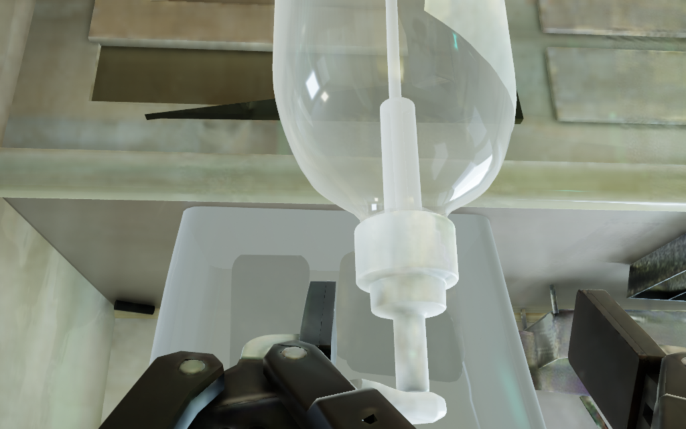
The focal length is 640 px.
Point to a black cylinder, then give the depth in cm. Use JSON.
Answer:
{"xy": [123, 308], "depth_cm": 105.6}

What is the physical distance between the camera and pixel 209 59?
758 millimetres

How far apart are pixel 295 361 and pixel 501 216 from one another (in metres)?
0.654

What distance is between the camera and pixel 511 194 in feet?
2.186

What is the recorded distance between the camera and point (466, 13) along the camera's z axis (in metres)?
0.171

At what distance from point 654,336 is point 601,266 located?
0.527 ft

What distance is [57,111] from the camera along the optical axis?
27.94 inches

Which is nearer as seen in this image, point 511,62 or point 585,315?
point 585,315

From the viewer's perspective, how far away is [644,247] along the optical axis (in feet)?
2.758

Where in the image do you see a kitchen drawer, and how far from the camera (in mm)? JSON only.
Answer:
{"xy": [639, 94], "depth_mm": 752}

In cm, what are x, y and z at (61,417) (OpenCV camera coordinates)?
(-38.4, 27.7, 87.3)

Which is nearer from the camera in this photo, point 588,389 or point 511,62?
point 588,389

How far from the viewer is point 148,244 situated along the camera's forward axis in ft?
2.702

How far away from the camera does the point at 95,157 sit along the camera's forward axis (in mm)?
652

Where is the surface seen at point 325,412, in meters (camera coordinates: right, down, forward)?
(-0.003, 0.030, 0.098)

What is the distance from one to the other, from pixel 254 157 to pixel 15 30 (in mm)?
315

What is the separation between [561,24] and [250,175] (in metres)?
0.432

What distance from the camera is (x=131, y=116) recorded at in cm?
71.2

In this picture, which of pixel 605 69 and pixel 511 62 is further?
pixel 605 69
